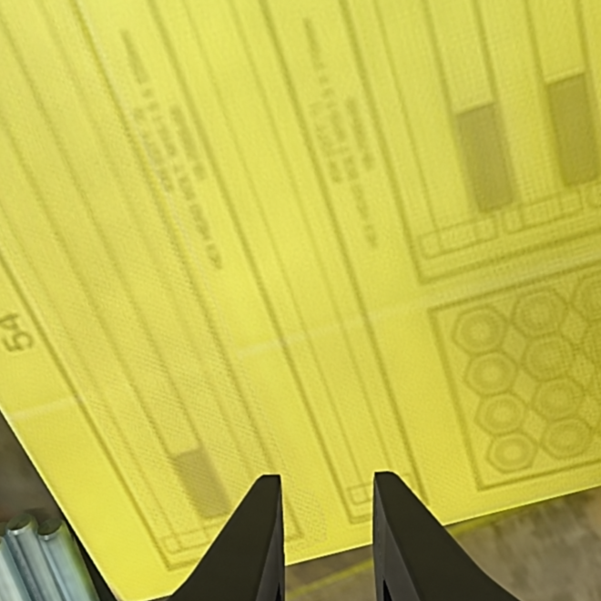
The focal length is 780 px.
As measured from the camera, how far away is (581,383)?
222mm

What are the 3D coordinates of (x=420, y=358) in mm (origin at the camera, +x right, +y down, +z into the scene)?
(33, 16, 218)

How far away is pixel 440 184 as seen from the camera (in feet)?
0.64

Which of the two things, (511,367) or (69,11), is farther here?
(511,367)

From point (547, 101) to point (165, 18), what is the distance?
0.09 metres

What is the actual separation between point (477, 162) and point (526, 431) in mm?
84

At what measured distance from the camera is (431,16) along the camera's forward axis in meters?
0.18

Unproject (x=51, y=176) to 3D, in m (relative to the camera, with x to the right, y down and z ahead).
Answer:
(-0.062, -0.031, 0.193)

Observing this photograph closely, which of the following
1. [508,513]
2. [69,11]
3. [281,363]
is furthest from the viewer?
[508,513]

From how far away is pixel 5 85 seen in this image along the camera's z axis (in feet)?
0.60

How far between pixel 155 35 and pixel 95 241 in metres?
0.05

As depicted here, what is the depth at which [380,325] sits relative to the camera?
0.21 metres

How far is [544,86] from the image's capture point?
0.609 ft

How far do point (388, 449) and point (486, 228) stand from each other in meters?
0.07

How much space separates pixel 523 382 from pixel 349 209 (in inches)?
2.86

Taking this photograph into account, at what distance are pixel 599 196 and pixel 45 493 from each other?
0.617 feet

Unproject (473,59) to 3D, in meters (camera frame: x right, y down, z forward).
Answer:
(0.040, -0.056, 0.182)

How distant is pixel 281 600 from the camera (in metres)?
0.10

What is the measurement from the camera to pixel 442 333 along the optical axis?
8.45 inches

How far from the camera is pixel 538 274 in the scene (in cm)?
20.7

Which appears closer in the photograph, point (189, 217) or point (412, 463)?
point (189, 217)

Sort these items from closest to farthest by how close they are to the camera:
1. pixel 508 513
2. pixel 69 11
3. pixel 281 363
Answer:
pixel 69 11 < pixel 281 363 < pixel 508 513

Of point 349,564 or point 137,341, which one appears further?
point 349,564
